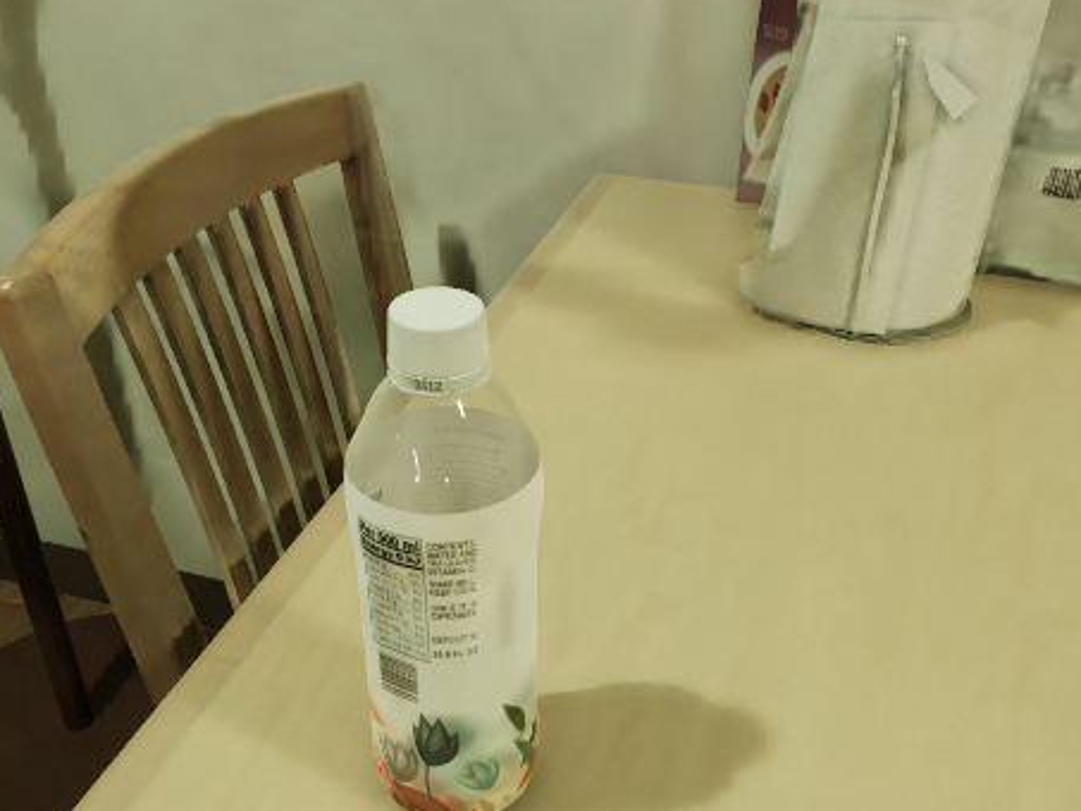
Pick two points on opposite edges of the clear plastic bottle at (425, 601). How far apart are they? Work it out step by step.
True size ≈ 6.1 cm
Edge pixels: (360, 604), (536, 596)
Apparent size = √((536 - 360)² + (604 - 596)²) = 176 px
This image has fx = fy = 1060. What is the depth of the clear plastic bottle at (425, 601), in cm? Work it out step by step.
Distance = focal length · true size / apparent size = 1060 · 6.1 / 176 = 36.7 cm
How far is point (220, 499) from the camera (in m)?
0.82
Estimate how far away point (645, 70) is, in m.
1.00
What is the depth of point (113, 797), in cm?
42.2
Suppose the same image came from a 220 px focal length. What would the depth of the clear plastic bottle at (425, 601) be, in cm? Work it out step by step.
Distance = focal length · true size / apparent size = 220 · 6.1 / 176 = 7.6 cm
